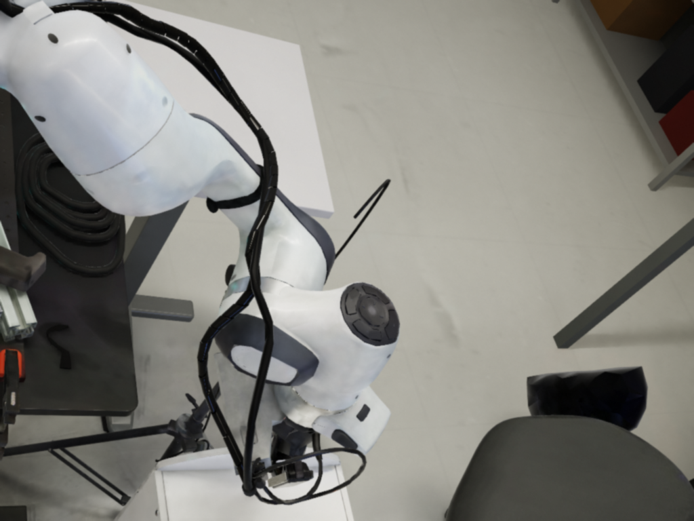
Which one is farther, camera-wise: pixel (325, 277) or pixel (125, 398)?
Pixel (125, 398)
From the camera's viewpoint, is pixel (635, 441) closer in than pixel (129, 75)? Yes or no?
No
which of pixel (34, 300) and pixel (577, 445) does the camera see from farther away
Pixel (577, 445)
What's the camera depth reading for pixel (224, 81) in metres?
Approx. 1.00 m
